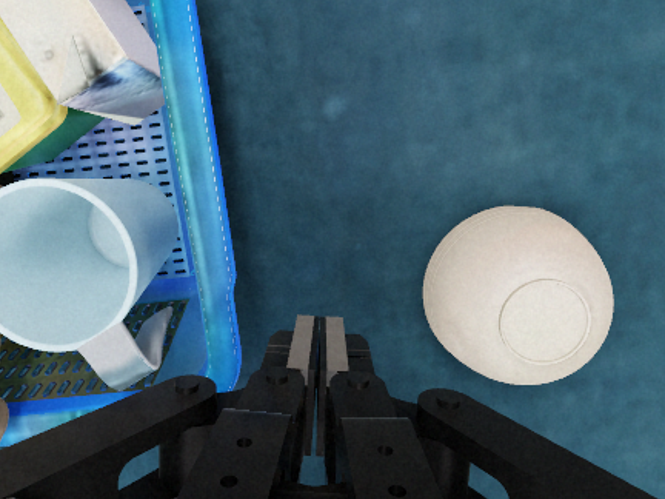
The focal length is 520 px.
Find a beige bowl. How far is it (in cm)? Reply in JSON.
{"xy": [550, 311], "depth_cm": 28.4}
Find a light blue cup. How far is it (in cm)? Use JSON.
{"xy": [102, 231], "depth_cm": 33.4}
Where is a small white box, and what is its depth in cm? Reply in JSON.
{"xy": [102, 66], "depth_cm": 23.7}
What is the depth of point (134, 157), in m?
0.327
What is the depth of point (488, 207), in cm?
33.1
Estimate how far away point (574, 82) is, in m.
0.316
